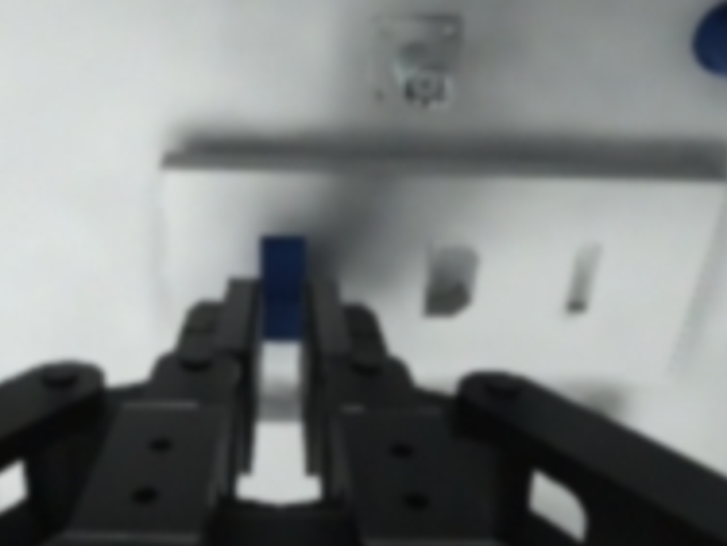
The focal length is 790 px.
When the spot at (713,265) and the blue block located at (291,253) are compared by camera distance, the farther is the spot at (713,265).
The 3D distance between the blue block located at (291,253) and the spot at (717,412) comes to 0.122 meters.
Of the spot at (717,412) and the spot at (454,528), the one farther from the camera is the spot at (717,412).
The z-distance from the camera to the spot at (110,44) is 0.147 meters.
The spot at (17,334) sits 0.178 meters from the camera.
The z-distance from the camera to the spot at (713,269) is 0.187 meters.
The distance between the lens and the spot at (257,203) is 0.158 meters.
